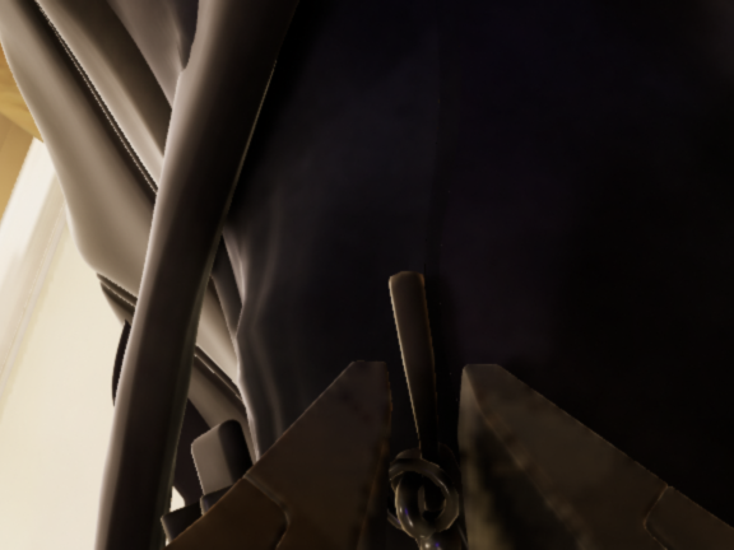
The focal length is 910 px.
Query: Give the depth of the surface at (x=432, y=541) relative to the camera. Use centimeters.
Result: ~10.9 cm
Query: How far does the surface at (x=552, y=283) lie from the point of view of this shot, in centimeters?
Result: ~12.9 cm
Query: Is the surface at (x=298, y=528) in front of the surface at (x=396, y=411), as seen from the camera? Yes or no?
Result: Yes
